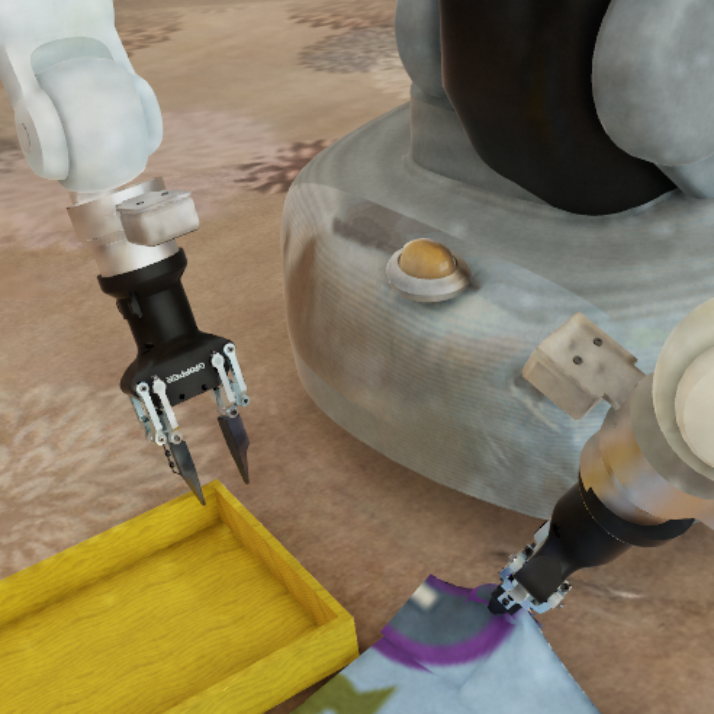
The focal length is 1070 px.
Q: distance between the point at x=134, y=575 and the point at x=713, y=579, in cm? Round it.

The 3D distance between the point at x=134, y=575 and the point at x=713, y=579 comes to 48 cm.

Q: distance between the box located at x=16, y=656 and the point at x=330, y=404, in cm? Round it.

The 3D distance between the box located at x=16, y=656 and the point at x=330, y=404 comes to 35 cm.

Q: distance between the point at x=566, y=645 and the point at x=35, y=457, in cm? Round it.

The 3D distance between the point at x=566, y=645 and the point at x=35, y=457 comes to 58 cm.

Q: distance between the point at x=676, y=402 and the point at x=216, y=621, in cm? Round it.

The 3D distance between the point at x=676, y=402 and the point at x=216, y=621 comes to 48 cm.

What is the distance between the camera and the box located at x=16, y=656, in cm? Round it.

Measured from the camera, the box located at x=16, y=656 is 84 cm away.

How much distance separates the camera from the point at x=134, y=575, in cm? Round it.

The depth of the point at x=134, y=575 is 91 cm.

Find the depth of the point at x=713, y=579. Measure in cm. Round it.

The camera sees the point at x=713, y=579 at a depth of 84 cm.

